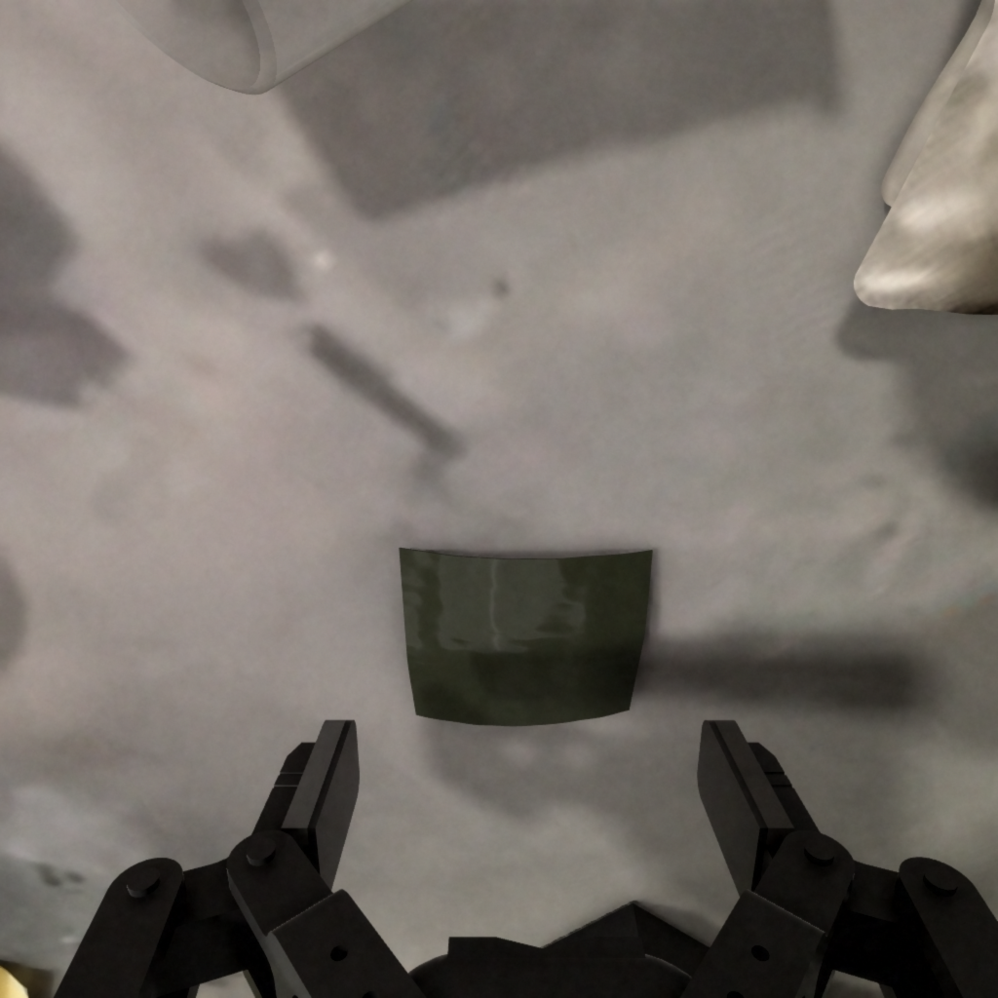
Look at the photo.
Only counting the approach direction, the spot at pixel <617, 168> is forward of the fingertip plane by 0.8cm.
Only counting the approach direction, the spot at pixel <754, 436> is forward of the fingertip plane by 2.4cm.
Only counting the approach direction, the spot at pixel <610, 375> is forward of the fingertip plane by 2.0cm.
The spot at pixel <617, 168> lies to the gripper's right.
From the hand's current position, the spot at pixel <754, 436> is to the right.
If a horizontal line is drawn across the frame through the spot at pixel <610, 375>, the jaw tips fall below it.
